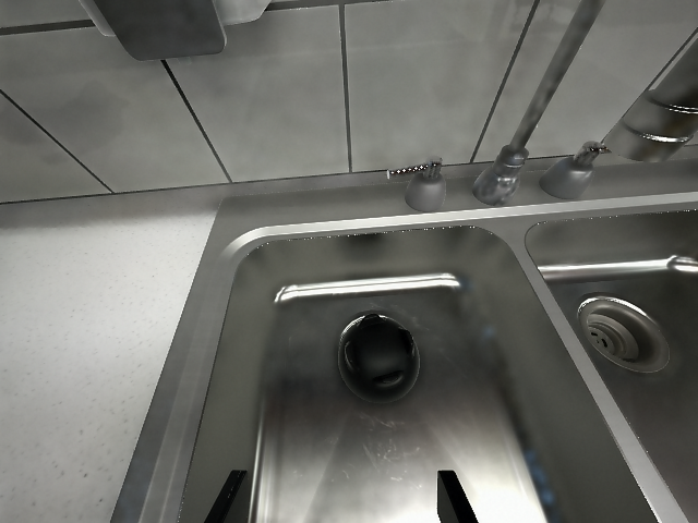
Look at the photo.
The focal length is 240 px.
Question: which is deeper pixel (217, 354) or the faucet handle at (592, 154)
Answer: faucet handle at (592, 154)

Question: Guess how far the black bowl at (368, 348) is from the lens. In cm, please.
Answer: 31.8

Question: Less than 70 cm from the camera: is that where pixel (160, 321) is? Reply YES or NO.
Answer: YES

Question: How much distance separates the camera from pixel (493, 168)? In cm, please.
Answer: 32.1

Question: Taking depth into account, what's the distance between pixel (493, 168) and the black bowl at (368, 348)? In cm, please.
Answer: 29.3

Question: quick q: pixel (238, 33) farther from cam than pixel (660, 382)? Reply YES or NO.
Answer: NO

Question: Kindly provide the distance between the faucet handle at (592, 154) and pixel (238, 33). In cm, please.
Answer: 44.0

Question: How far does the camera sit from pixel (276, 222)? In cm, please.
Answer: 34.6

